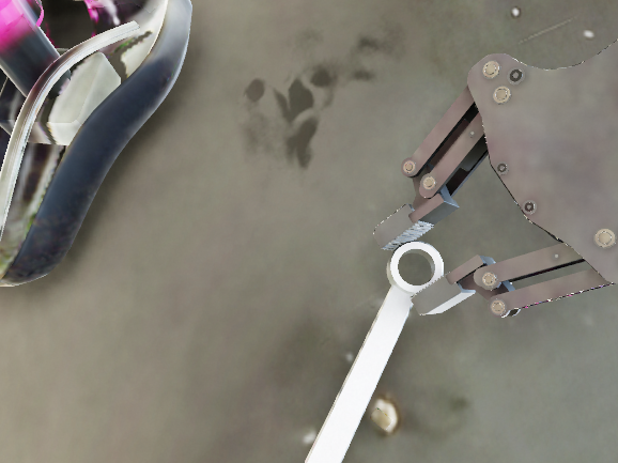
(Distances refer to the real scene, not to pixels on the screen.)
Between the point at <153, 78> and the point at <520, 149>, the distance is 17.4 centimetres.
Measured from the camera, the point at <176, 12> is 29.8 centimetres away.
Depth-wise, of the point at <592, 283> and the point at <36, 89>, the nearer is the point at <592, 283>.
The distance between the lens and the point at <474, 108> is 22.9 centimetres.
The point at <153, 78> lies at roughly 29.6 centimetres from the camera.
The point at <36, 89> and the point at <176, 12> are 7.5 centimetres apart.
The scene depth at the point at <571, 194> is 19.8 centimetres.
